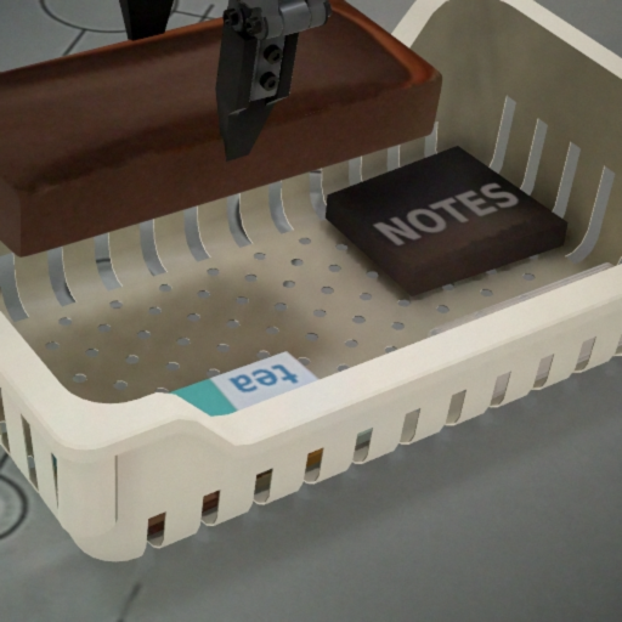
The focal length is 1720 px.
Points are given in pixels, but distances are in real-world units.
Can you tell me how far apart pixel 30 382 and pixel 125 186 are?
0.075 m

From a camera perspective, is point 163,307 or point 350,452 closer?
point 350,452

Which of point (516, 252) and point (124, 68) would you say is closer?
point (124, 68)

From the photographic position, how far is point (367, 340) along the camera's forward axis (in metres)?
0.667

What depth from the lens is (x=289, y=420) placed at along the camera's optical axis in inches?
21.21

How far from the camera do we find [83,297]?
0.677 m

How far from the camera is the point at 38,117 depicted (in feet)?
1.825

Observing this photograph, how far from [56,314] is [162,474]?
0.148 meters

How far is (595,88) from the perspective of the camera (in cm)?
69.5

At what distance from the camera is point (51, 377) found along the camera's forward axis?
1.687 feet

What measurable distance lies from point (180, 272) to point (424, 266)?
99 millimetres

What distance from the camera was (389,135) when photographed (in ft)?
1.987

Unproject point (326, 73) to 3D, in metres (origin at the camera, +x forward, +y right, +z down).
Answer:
(0.594, 0.005, -0.082)

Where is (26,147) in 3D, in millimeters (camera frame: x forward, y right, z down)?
(544, -90, -52)

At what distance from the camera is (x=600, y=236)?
0.714 meters

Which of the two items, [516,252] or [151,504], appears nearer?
[151,504]

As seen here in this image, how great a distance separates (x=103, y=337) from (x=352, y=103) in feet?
0.471
